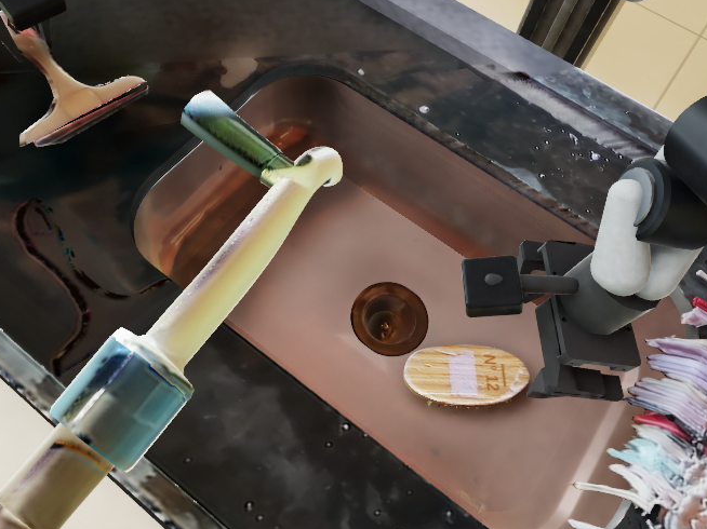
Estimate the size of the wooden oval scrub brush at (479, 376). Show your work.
Physical span: about 12.9 cm
Opposite edges: (403, 376), (529, 376)
Apparent span = 529 - 403 = 126 px
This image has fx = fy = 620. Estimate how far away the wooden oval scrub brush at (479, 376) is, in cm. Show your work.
Depth = focal length * physical span / apparent span = 620 * 12.9 / 126 = 63.5 cm
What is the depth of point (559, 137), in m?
0.656
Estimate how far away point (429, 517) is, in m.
0.467
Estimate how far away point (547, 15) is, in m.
0.822
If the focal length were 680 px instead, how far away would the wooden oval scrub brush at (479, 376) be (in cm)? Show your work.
Depth = focal length * physical span / apparent span = 680 * 12.9 / 126 = 69.6 cm
